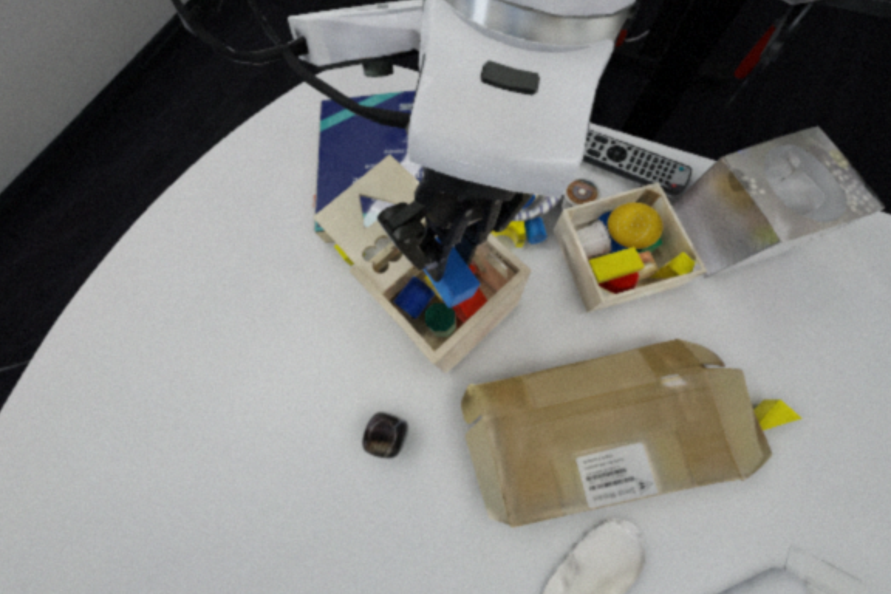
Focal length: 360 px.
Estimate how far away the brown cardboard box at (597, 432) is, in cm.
39.4
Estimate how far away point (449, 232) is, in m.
0.261
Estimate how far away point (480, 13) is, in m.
0.130
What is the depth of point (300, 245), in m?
0.567
